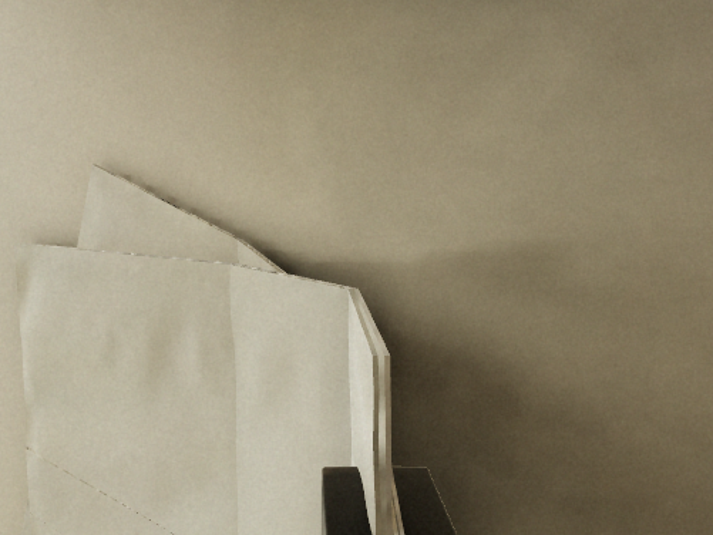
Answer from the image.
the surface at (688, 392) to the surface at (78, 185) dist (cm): 11.4
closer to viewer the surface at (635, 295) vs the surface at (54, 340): surface at (635, 295)
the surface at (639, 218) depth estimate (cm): 9.7
